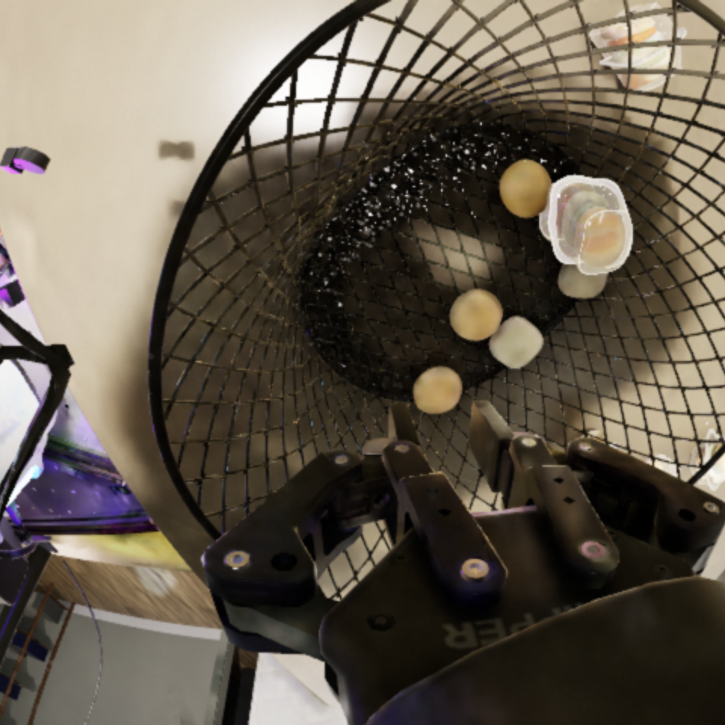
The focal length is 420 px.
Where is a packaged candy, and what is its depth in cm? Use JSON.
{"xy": [583, 239], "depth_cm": 13.3}
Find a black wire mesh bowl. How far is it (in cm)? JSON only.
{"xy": [154, 373], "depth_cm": 7.9}
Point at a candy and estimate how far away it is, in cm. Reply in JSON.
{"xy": [444, 393], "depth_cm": 19.8}
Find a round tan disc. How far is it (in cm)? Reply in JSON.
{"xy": [468, 311], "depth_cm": 17.5}
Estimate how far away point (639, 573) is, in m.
0.068
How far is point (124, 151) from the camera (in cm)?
14.6
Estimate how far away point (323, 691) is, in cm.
54.2
